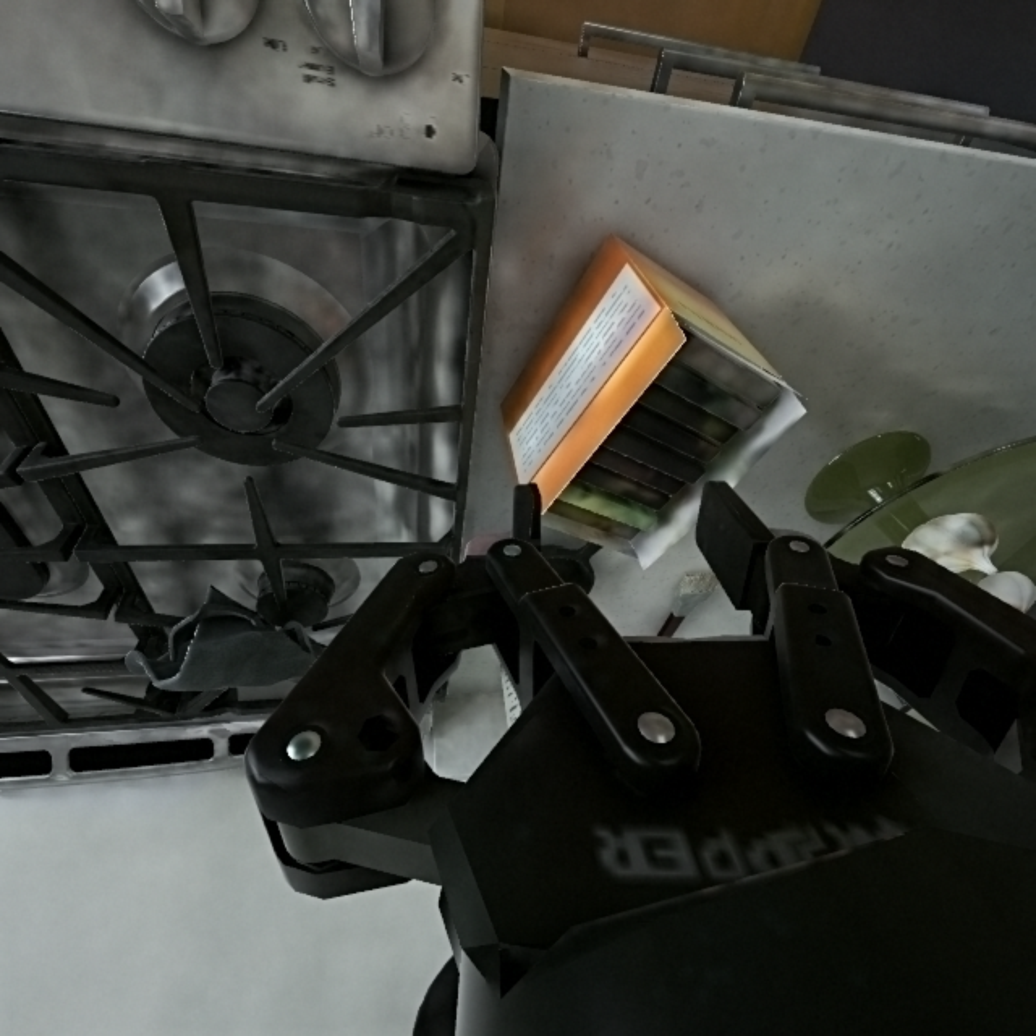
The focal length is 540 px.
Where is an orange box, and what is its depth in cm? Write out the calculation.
Location: (596, 347)
Endpoints: (565, 532), (718, 307)
Size in the image = sqrt((718 - 565)**2 + (532 - 307)**2) = 272 px
Physical size ~ 16.1 cm
Depth = focal length * physical size / size in the image = 540 * 16.1 / 272 = 32.0 cm
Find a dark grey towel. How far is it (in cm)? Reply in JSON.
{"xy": [235, 645], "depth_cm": 39.9}
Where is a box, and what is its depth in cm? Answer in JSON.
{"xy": [598, 518], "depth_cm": 33.5}
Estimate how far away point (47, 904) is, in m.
0.511
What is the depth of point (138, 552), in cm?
39.1
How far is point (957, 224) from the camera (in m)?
0.348
